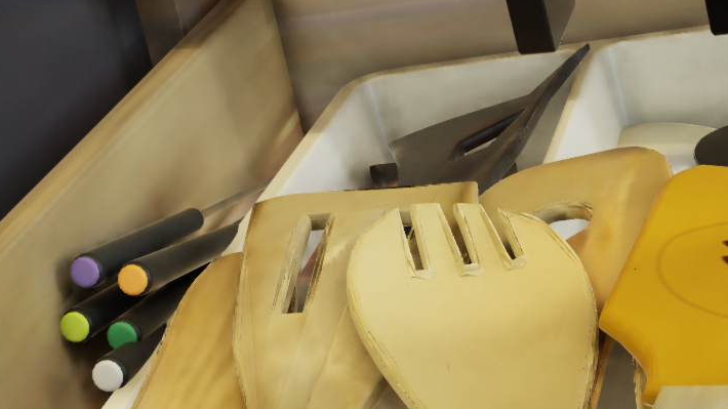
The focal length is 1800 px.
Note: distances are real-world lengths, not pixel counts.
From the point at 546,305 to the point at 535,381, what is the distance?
0.034 m

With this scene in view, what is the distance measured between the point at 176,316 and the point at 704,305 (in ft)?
0.500

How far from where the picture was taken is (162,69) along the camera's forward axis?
615 millimetres

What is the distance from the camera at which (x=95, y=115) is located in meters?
0.625

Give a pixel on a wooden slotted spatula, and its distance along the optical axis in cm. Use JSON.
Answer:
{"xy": [466, 357], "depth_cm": 43.1}

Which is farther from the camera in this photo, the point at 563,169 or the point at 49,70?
the point at 49,70

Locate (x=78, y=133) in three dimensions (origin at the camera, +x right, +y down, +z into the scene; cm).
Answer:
(-9.7, -2.4, 61.0)

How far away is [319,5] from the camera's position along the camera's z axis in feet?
2.306

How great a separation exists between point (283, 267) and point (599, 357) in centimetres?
9.5

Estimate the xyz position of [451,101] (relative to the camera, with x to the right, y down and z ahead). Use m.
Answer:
(0.034, -0.039, 0.691)

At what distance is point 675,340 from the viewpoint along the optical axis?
0.414 metres

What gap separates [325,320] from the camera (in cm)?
46.4

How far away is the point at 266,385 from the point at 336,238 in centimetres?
6.4

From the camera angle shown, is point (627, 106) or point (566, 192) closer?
point (566, 192)

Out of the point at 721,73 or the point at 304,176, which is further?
the point at 721,73

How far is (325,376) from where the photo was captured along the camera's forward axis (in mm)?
442

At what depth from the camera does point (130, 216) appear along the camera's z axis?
0.559m

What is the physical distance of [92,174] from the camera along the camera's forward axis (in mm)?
536
